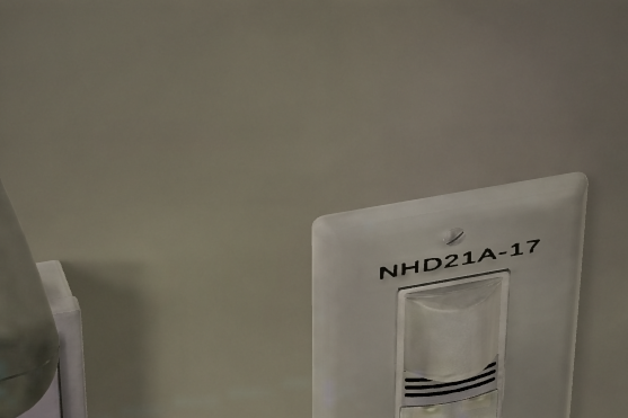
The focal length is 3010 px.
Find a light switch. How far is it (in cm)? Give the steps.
Position in the image: (426, 334)
Edge pixels: (312, 344), (574, 344)
Apparent size = 574 - 312 = 262 px
Physical size ≈ 7.9 cm
Depth = focal length * physical size / apparent size = 3010 * 7.9 / 262 = 90.8 cm
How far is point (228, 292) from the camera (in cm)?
82.4
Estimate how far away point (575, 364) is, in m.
0.88
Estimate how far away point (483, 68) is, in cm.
79.4
